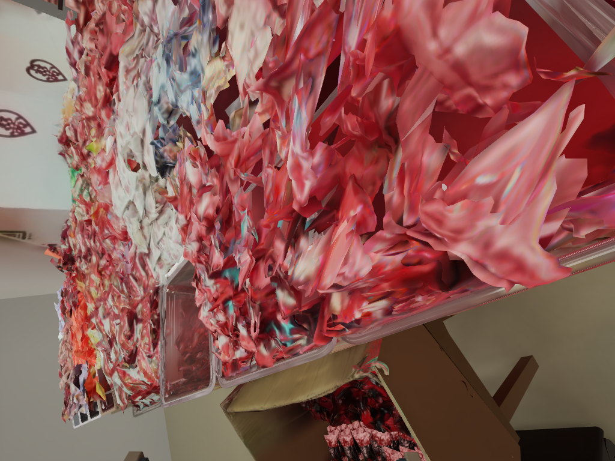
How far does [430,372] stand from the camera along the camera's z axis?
0.42m

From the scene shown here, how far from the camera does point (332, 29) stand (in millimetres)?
132

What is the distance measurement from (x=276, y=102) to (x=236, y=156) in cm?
8.1

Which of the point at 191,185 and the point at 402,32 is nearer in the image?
the point at 402,32

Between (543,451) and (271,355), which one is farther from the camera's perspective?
(543,451)

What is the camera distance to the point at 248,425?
62.1 centimetres

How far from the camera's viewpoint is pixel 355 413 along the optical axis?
2.019 ft

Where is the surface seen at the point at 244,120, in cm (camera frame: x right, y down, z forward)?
(-5.2, -9.1, 24.6)

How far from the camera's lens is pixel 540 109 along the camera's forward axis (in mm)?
100

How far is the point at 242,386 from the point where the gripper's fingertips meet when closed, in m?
0.58

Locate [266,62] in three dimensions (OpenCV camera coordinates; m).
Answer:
(-0.022, -0.090, 0.160)

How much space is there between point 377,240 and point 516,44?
9.3cm

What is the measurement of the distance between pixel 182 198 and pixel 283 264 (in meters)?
0.16

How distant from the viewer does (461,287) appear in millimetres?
155

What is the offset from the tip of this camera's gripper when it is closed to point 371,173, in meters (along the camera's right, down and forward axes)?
(0.045, -0.105, 0.054)

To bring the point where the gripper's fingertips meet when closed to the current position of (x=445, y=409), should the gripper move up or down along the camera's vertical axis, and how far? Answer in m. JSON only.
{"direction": "down", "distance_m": 0.166}

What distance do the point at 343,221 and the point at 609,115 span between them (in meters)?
0.12

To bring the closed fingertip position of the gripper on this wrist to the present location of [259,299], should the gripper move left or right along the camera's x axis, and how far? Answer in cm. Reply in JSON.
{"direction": "left", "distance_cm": 2.8}

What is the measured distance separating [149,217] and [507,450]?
2.154 ft

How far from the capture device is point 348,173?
0.17 meters

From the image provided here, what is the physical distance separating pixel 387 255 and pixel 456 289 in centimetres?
4.4

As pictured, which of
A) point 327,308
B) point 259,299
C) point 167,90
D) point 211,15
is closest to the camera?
point 327,308

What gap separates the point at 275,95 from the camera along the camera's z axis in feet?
0.53

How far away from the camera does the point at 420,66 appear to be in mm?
122

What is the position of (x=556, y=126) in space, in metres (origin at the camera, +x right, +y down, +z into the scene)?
(0.081, -0.034, 0.097)

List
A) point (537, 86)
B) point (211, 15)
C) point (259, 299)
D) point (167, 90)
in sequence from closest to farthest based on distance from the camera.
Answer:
point (537, 86) < point (259, 299) < point (211, 15) < point (167, 90)

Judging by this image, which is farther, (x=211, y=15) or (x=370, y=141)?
(x=211, y=15)
